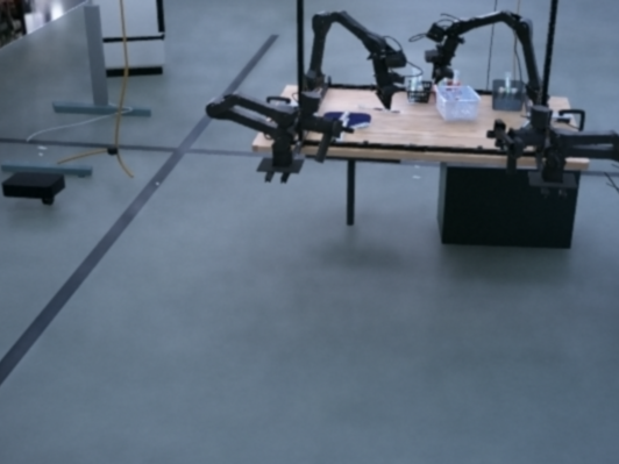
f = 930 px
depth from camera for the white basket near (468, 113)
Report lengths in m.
3.71 m from the camera.

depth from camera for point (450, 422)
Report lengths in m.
3.18 m from the camera.

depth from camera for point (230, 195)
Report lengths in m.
4.94 m from the camera.

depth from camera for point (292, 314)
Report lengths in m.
3.83 m from the camera.

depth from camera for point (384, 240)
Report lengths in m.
4.46 m from the camera.

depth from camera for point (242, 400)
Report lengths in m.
3.29 m from the camera.

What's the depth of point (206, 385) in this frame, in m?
About 3.38 m.

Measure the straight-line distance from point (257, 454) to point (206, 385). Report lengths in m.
~0.44 m

